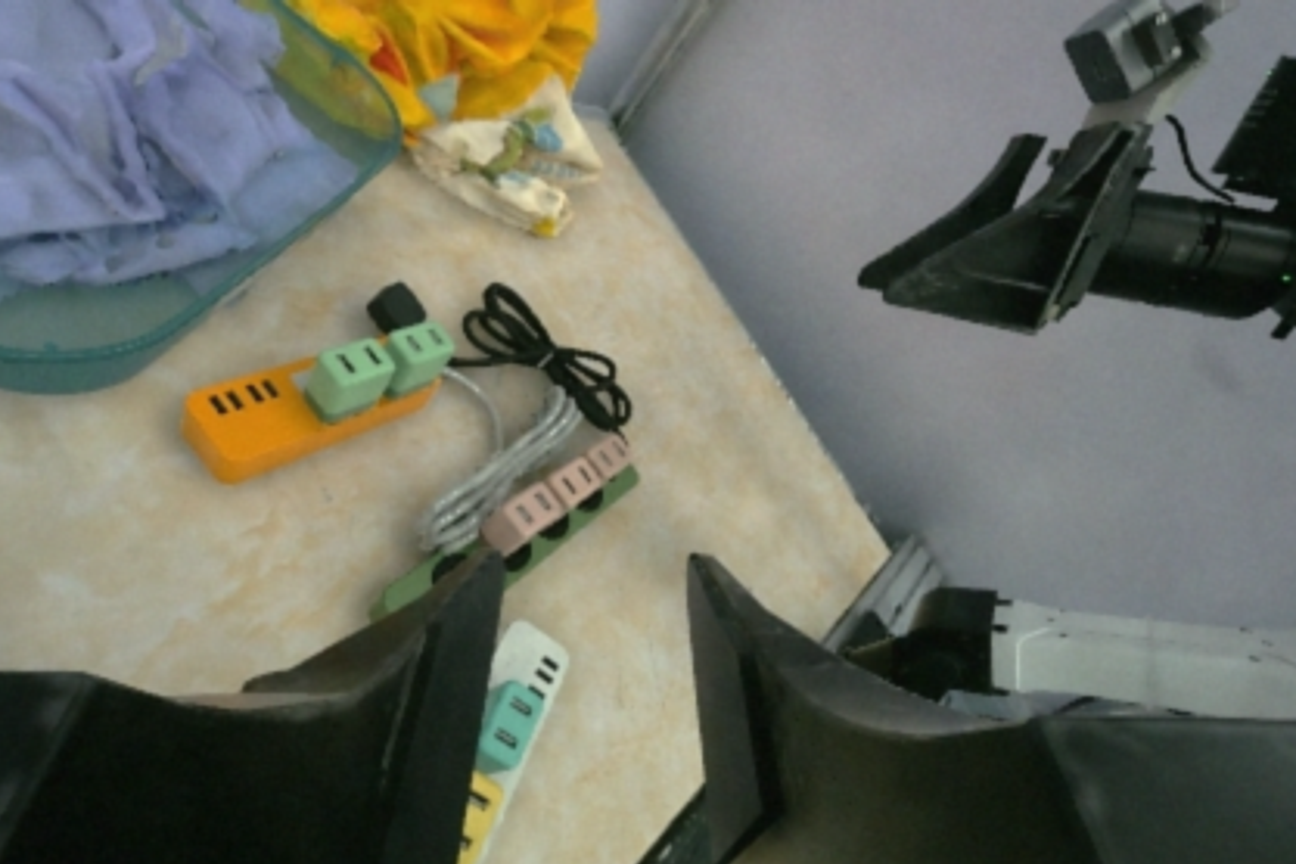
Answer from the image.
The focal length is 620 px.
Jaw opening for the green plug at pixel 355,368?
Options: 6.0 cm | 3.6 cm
6.0 cm
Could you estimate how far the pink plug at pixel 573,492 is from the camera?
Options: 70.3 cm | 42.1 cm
42.1 cm
